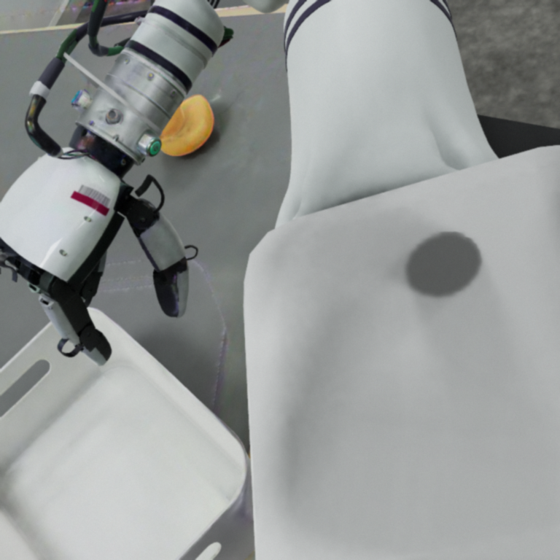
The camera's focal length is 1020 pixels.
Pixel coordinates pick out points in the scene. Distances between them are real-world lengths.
Euclidean the point at [87, 53]–the point at [323, 536] = 108.8 centimeters
depth reading for the point at [265, 400] = 34.2 centimeters
distance the point at [322, 337] to the point at [523, 289] = 6.8 centimeters
distance camera to the point at [322, 337] = 34.3 centimeters
the point at [265, 400] / the point at [284, 265] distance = 5.2 centimeters
the point at [523, 289] observed depth = 32.5 centimeters
measured depth of the point at [284, 265] = 36.6 centimeters
